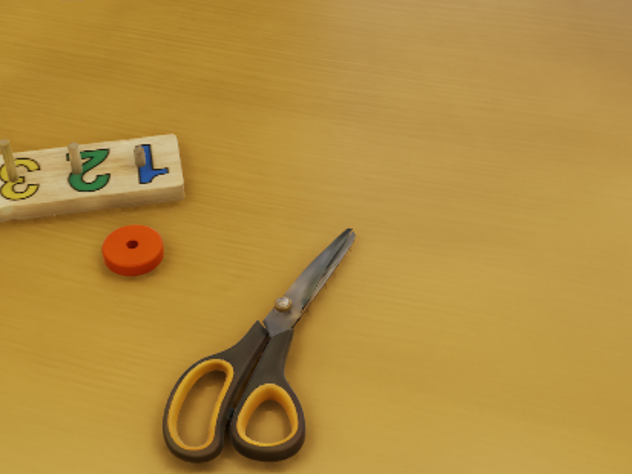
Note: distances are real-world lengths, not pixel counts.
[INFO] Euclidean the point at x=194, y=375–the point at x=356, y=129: 24 centimetres
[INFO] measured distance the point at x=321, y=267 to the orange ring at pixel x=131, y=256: 11 centimetres
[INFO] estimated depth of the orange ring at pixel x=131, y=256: 82 centimetres
